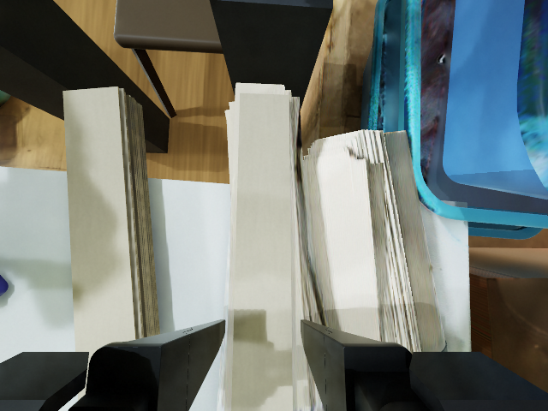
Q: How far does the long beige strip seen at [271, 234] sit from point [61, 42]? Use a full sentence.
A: In the real scene, point [61, 42] and the long beige strip seen at [271, 234] are separated by 0.542 metres, point to point.
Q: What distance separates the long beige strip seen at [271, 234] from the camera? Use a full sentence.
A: Measured from the camera, the long beige strip seen at [271, 234] is 0.141 metres away.
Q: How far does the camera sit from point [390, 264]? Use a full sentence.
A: Point [390, 264] lies at roughly 0.159 metres from the camera.
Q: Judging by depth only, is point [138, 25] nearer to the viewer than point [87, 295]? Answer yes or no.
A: no
